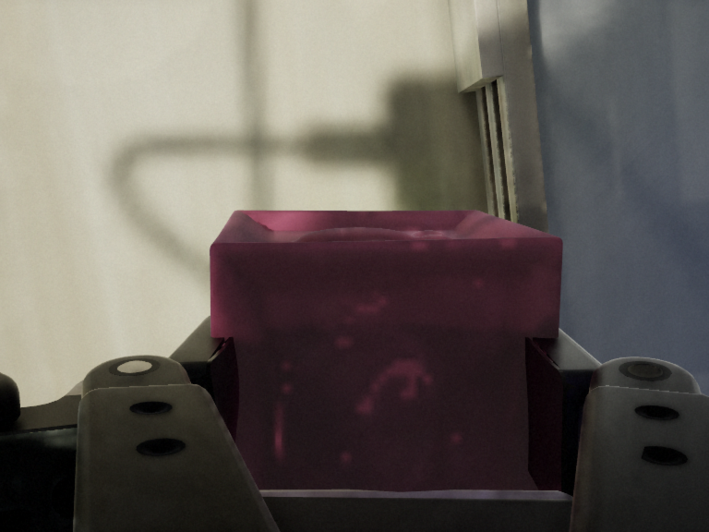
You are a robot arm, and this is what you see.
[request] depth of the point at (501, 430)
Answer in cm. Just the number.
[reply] 12.8
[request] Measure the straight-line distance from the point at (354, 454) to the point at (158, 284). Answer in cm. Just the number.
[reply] 15.5
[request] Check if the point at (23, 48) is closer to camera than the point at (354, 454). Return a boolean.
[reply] False
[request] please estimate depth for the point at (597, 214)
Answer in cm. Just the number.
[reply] 26.6
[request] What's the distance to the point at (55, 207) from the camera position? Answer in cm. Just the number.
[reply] 26.1
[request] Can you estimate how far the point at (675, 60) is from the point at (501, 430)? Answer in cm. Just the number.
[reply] 17.9
